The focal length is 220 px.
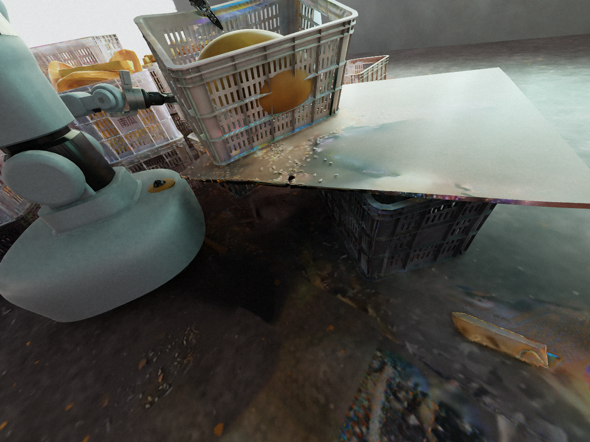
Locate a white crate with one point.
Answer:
(122,128)

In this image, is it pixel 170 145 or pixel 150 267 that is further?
pixel 170 145

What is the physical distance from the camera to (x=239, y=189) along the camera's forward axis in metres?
1.10

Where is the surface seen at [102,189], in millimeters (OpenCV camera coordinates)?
(-576, -94, 656)

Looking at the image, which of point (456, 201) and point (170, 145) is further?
point (170, 145)

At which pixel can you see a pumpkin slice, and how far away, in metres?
[462,323], 0.505 metres

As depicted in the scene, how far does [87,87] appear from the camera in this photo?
842 mm

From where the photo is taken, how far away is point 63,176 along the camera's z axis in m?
0.55

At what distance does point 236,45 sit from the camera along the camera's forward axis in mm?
558

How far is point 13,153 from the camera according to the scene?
0.54 meters

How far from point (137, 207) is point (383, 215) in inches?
28.33

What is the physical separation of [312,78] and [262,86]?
0.18 meters

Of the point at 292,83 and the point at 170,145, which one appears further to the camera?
the point at 170,145

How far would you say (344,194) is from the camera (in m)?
0.67

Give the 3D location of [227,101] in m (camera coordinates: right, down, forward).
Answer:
(-0.191, -0.337, 0.619)

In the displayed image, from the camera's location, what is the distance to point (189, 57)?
726 millimetres

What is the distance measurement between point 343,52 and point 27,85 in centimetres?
79.7

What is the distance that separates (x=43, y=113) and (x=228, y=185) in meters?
0.68

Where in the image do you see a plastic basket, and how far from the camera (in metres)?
(201, 111), 0.556 metres

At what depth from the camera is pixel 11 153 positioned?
1.796 ft
